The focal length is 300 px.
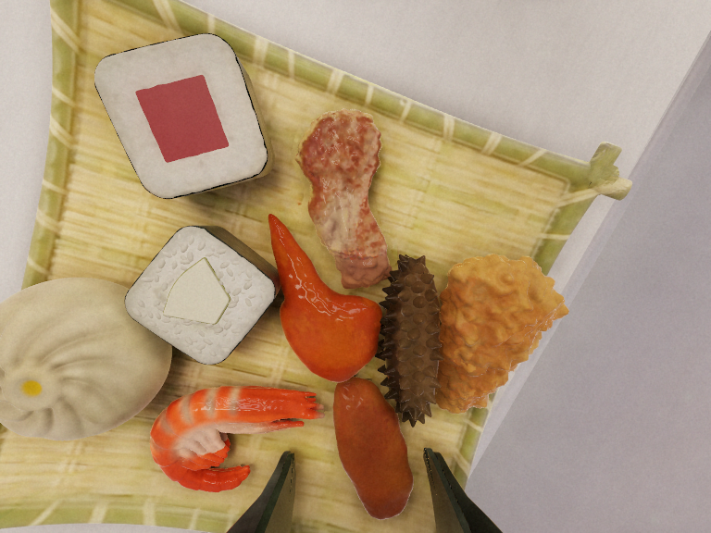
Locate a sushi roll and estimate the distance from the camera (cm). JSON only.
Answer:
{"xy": [184, 103], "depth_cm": 9.2}

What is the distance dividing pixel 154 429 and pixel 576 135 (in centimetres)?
23.5

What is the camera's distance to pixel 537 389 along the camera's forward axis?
223 millimetres

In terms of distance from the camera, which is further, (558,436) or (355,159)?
(558,436)

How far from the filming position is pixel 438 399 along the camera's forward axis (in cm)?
13.4

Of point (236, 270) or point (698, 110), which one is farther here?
point (698, 110)

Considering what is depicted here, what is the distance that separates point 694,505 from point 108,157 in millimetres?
282

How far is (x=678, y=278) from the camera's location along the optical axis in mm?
175

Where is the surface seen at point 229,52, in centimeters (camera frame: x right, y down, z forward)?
(-3.8, -6.4, 9.0)

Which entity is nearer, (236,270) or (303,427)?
(236,270)

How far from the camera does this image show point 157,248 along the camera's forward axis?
125 millimetres

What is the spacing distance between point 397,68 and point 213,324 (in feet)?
0.44

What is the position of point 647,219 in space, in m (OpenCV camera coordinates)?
(0.201, -0.032, 0.207)

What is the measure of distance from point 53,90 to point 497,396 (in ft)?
0.77

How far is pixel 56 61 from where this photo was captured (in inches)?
3.95

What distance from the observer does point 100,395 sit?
0.324 ft

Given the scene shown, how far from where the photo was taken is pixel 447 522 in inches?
4.45

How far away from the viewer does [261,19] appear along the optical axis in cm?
12.6
